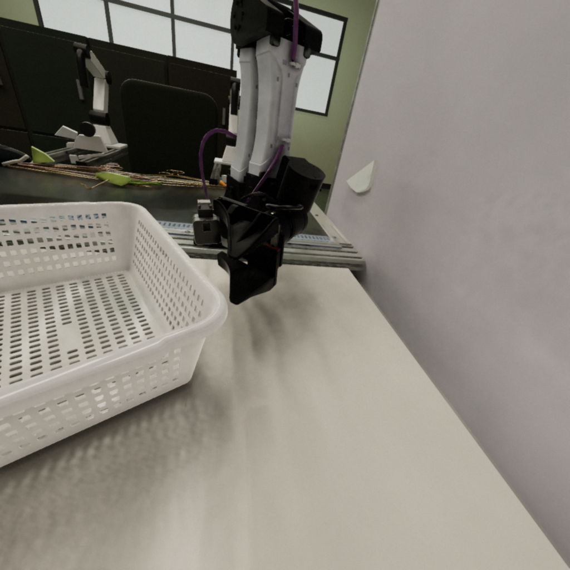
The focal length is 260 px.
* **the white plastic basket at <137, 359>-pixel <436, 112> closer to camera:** The white plastic basket at <137, 359>.
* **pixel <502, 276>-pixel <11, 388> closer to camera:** Pixel <11, 388>.
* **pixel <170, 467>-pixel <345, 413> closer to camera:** Pixel <170, 467>.
